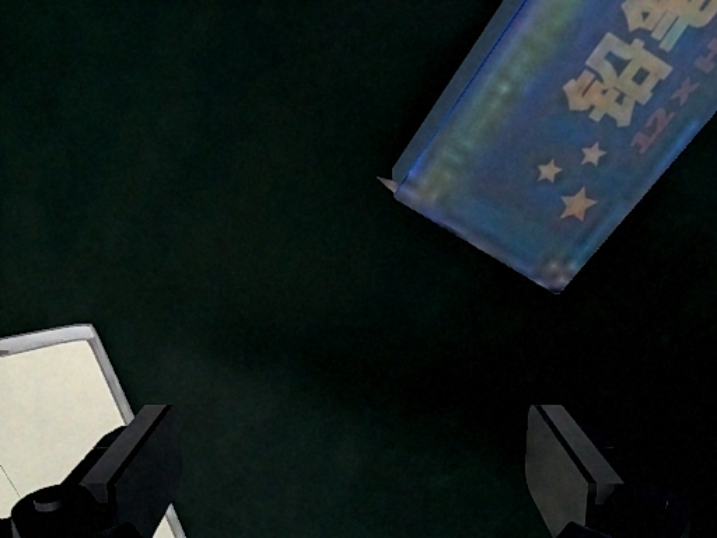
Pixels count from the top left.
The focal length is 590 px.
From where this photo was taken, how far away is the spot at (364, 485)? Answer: Roughly 22.6 cm
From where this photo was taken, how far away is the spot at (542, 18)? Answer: Roughly 13.3 cm
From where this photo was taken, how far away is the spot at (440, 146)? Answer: Roughly 14.5 cm
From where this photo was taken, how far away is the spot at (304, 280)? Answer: Roughly 19.2 cm
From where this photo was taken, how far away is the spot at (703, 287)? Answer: Roughly 18.8 cm
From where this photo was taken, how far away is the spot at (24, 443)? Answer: Roughly 21.2 cm
